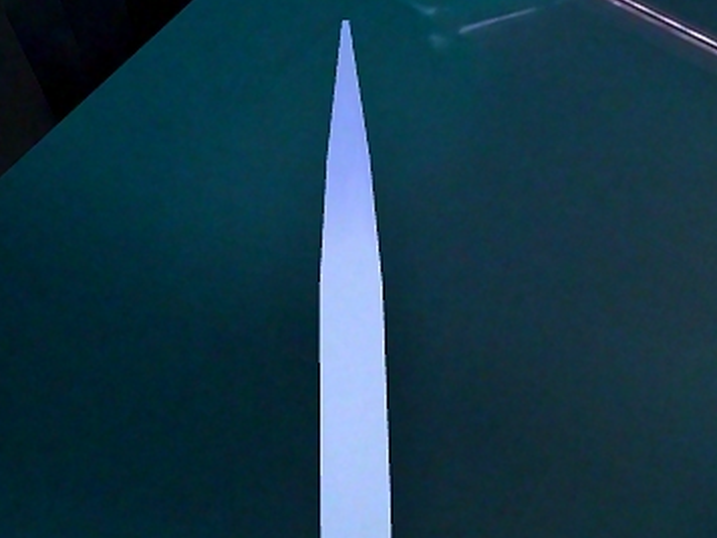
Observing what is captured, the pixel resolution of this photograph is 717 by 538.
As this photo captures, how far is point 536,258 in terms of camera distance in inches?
7.57

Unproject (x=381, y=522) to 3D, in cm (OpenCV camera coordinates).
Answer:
(0.3, 3.0, 11.1)

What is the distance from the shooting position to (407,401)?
0.178 metres

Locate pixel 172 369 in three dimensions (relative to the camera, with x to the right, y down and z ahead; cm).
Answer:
(-3.6, 2.0, 18.2)

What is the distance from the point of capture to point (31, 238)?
0.643ft

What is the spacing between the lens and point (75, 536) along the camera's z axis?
0.547 feet

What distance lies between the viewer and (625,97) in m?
0.212

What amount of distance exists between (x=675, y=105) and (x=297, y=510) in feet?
0.402

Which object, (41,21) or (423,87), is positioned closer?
(423,87)

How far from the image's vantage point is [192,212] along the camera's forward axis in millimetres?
199

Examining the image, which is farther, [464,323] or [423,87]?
[423,87]

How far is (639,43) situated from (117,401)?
14.2 centimetres

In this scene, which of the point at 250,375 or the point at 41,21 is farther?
the point at 41,21

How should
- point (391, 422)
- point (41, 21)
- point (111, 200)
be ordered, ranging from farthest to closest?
point (41, 21)
point (111, 200)
point (391, 422)

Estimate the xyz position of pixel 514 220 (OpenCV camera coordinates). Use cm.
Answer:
(3.3, -1.0, 19.7)

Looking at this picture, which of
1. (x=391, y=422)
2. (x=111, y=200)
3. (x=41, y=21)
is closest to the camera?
(x=391, y=422)

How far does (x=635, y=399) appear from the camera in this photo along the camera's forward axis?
0.178 meters

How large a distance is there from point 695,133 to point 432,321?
0.075 metres

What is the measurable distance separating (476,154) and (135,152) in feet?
0.246

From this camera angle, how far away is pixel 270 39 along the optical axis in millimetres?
221

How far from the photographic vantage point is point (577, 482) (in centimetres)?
17.0

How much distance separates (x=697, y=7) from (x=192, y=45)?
0.121m

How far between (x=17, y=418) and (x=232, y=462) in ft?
0.139
